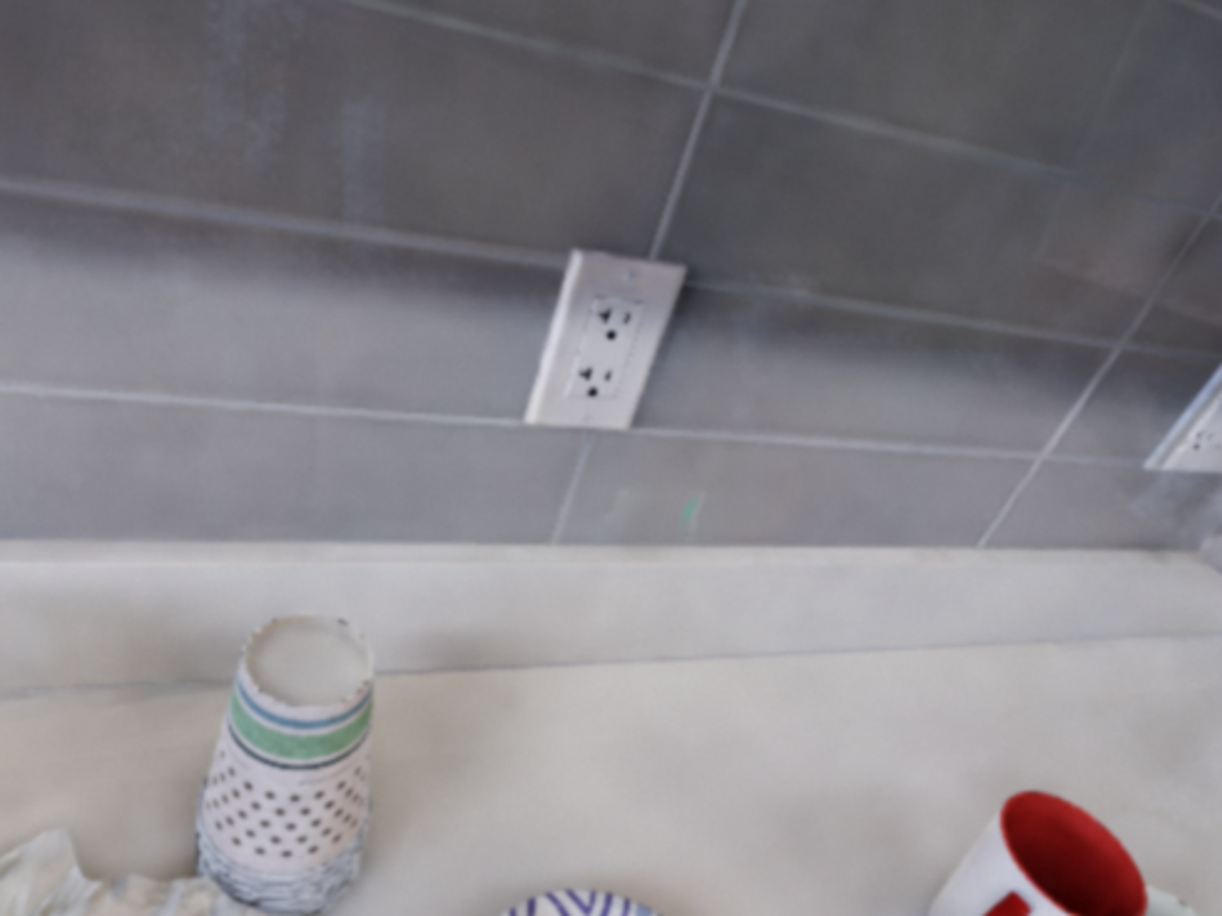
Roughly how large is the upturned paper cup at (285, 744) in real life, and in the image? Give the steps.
Actual span ≈ 13.2 cm
Edge pixels: (281, 878), (289, 615)
Apparent span = √((289 - 281)² + (878 - 615)²) = 263 px
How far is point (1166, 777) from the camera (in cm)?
80.0
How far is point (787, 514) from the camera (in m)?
0.697
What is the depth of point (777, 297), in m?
0.562
